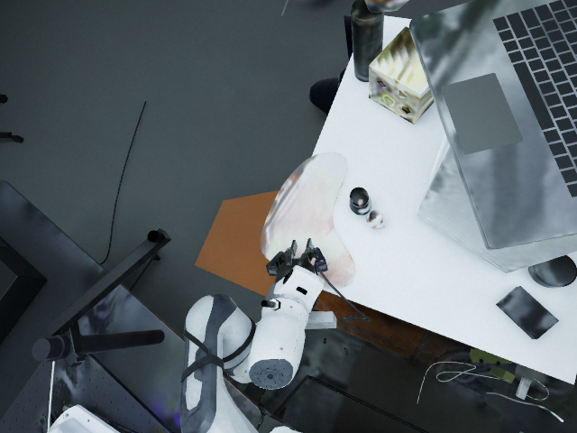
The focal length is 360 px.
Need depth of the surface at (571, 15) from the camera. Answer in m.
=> 0.505 m
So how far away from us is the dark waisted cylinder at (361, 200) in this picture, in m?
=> 0.856 m
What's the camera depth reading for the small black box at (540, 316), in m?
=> 0.756 m
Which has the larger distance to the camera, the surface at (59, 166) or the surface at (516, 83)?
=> the surface at (59, 166)
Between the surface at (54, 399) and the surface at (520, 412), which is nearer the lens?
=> the surface at (54, 399)
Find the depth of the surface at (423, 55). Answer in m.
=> 0.535 m
